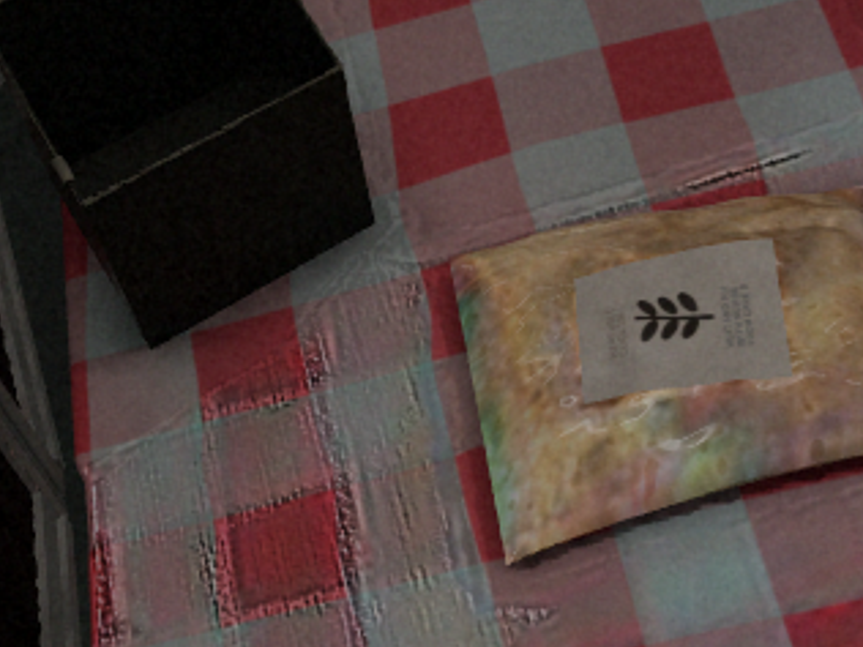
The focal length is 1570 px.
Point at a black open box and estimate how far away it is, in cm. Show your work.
Position in the image: (167, 170)
Edge pixels: (55, 184), (321, 33)
Apparent size = sqrt((321 - 55)^2 + (184 - 33)^2) = 306 px
Actual size: about 10.6 cm
Distance from the camera = focal length * actual size / apparent size = 1570 * 10.6 / 306 = 54.4 cm
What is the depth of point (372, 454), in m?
0.53
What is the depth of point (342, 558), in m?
0.52
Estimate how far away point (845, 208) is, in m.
0.52
